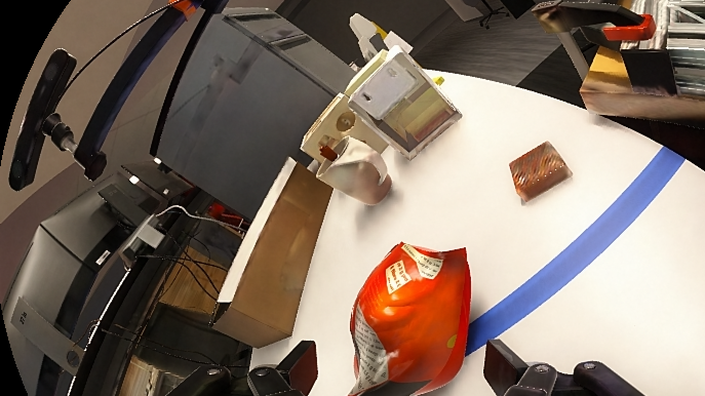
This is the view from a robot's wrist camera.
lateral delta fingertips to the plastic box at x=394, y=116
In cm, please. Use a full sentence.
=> Laterally, the plastic box at x=394, y=116 lies away from the gripper tips by 0.3 cm to the left.
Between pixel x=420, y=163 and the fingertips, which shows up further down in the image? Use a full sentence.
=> The fingertips are further down in the image.
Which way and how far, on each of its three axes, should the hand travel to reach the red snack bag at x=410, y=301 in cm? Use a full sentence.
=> In the end effector's own frame, reaching the red snack bag at x=410, y=301 takes a move of 0.7 cm to the right, 2.2 cm up and 2.9 cm forward.
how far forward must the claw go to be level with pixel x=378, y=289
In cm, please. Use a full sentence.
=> Projected onto the approach axis, the distance from the fingertips to pixel x=378, y=289 comes to 4.5 cm.
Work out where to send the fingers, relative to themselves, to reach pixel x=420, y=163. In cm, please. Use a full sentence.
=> The hand-frame displacement from the fingertips to pixel x=420, y=163 is 3.6 cm to the right, 17.5 cm up and 26.6 cm forward.
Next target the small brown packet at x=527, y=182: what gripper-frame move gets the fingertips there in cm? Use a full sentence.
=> Seen from the gripper's frame, the fingertips reach the small brown packet at x=527, y=182 by moving 11.0 cm to the right, 10.9 cm up and 7.1 cm forward.
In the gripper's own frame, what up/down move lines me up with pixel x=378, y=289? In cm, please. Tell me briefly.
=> You'd move 2.6 cm up.
